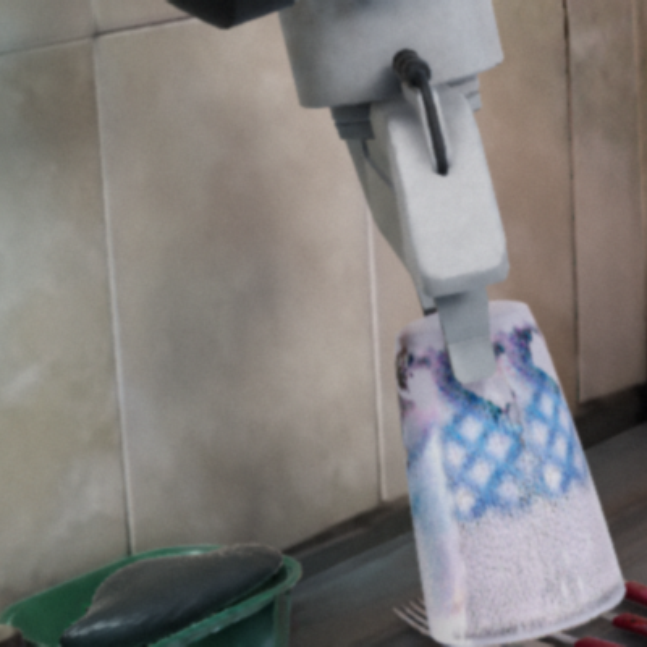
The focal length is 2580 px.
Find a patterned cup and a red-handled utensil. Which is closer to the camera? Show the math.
Patterned cup: pixel (520, 500), depth ≈ 107.4 cm
Red-handled utensil: pixel (646, 625), depth ≈ 126.2 cm
Comparison: 107.4 < 126.2
Answer: patterned cup
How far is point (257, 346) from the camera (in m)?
1.298
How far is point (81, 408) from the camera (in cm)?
119.9
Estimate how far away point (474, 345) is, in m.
1.056
